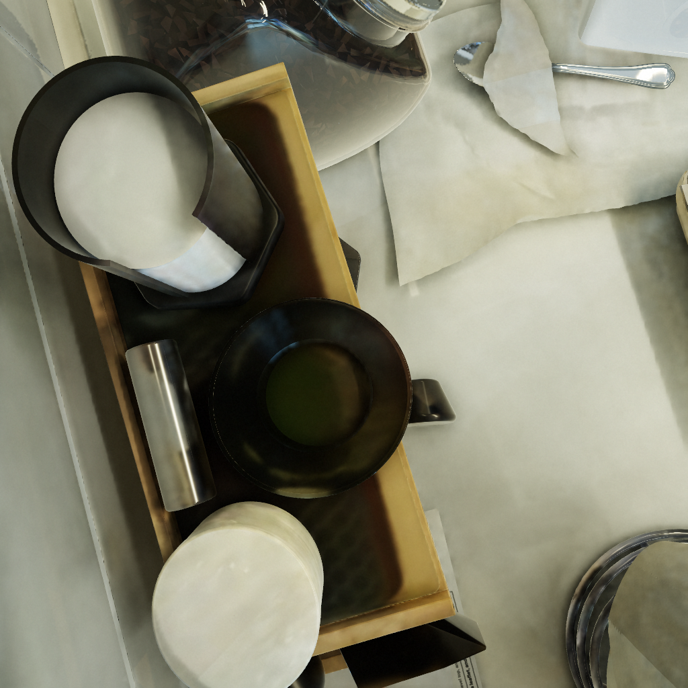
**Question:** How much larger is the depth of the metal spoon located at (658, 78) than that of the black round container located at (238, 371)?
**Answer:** about 20.3cm

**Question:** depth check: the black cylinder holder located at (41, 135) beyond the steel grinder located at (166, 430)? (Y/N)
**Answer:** N

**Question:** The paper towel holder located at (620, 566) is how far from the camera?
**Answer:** about 41.4cm

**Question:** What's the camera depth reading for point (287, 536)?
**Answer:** about 22.5cm

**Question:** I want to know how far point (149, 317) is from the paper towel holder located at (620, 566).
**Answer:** about 36.2cm

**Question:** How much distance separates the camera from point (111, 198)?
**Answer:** about 20.4cm

